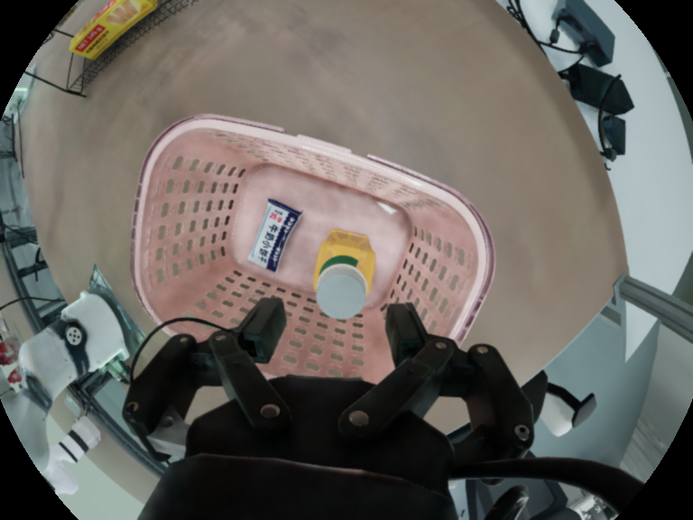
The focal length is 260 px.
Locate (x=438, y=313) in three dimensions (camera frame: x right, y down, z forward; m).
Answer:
(0.080, 0.047, 0.211)

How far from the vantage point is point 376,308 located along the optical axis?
0.35m

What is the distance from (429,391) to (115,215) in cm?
54.6

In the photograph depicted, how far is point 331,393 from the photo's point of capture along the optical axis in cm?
8.1

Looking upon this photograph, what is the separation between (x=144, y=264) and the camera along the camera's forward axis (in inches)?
7.26

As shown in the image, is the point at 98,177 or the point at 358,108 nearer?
the point at 358,108

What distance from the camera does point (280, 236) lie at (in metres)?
0.32

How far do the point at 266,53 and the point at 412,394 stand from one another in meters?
0.42

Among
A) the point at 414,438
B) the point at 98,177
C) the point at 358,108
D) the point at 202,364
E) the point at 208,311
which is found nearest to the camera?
the point at 414,438

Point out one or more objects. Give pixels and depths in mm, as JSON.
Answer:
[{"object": "orange bottle", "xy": [342, 253], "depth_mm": 231}, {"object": "packet", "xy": [281, 224], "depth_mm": 315}, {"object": "pink basket", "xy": [340, 200], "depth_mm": 327}]

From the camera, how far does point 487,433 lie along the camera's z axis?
0.06m

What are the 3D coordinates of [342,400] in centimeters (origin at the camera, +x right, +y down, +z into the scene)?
(-0.1, 4.7, 7.7)

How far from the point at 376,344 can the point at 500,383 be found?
211 mm

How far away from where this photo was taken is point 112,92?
0.28 m

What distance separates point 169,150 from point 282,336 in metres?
0.20

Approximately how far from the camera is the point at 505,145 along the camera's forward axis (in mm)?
301

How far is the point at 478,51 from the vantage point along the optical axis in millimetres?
263

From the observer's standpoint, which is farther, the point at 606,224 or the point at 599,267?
the point at 599,267
